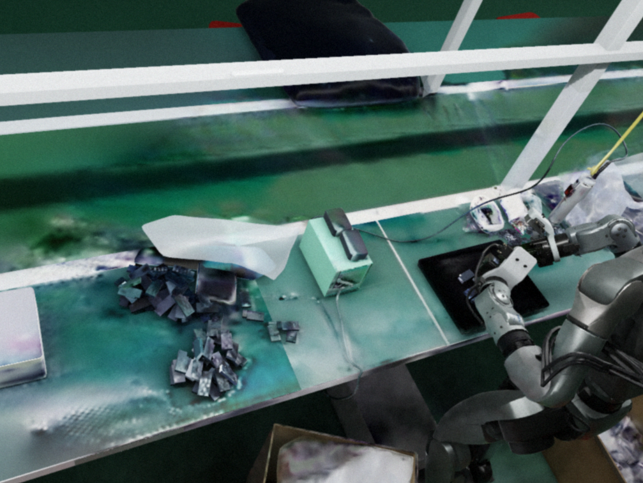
Q1. Estimate the camera's range to the green power box at pixel [327, 273].
A1. 3.9 feet

Q2. For this photo, is the translucent bag at pixel [256, 257] or the cardboard box at pixel [257, 477] closer to the camera?
A2. the translucent bag

Q3. Looking at this photo, what's the depth of the spot at pixel [248, 317]?
A3. 3.7 feet

Q4. Let me know the depth of the spot at pixel [233, 135].
A4. 4.8 feet

Q5. In this picture, how far from the camera is the spot at pixel [98, 34]?
A5. 5.1 feet

